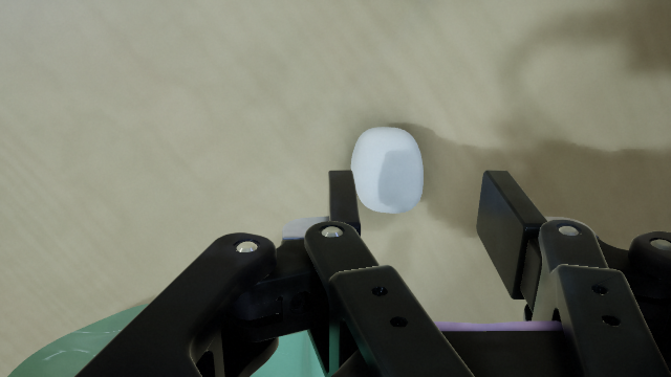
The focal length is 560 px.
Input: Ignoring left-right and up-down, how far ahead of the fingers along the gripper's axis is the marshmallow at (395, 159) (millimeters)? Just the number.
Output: 27
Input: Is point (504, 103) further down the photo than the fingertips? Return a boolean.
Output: false
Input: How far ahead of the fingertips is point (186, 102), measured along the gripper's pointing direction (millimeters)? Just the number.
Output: 53
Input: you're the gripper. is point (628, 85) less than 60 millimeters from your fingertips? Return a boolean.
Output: false
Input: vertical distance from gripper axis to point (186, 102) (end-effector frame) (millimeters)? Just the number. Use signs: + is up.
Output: 16
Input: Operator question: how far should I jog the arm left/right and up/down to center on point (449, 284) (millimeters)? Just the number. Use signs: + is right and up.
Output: [27, -67]
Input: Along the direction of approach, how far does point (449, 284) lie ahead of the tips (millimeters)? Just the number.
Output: 51
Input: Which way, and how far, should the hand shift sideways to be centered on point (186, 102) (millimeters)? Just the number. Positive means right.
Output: -80
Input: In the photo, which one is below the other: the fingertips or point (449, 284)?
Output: point (449, 284)
